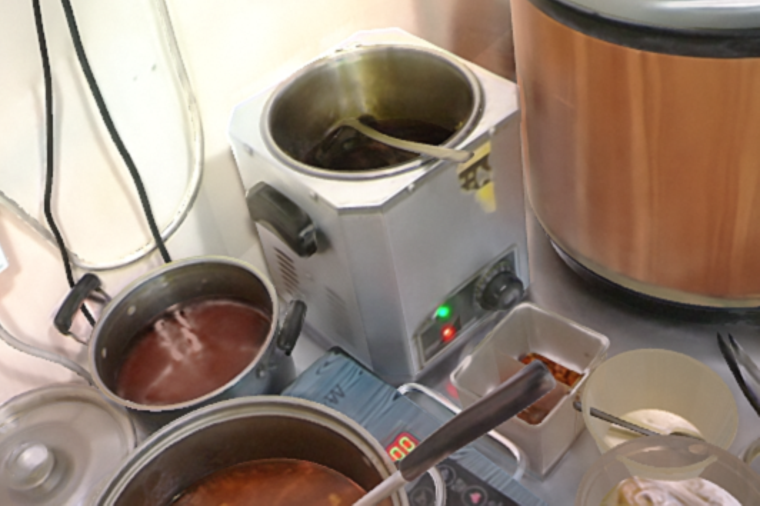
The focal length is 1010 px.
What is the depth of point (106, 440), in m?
0.88
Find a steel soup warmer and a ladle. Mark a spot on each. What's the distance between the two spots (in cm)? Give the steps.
Steel soup warmer: pixel (359, 263), depth ≈ 86.3 cm
Ladle: pixel (410, 146), depth ≈ 87.6 cm
Offset across the image ≈ 11.0 cm
Depth offset = 87.6 − 86.3 = 1.3 cm
Distance = √(offset across the image² + depth offset²) = √(11.0² + 1.3²) = 11.1 cm
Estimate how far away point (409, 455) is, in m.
0.69
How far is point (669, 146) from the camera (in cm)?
83.0
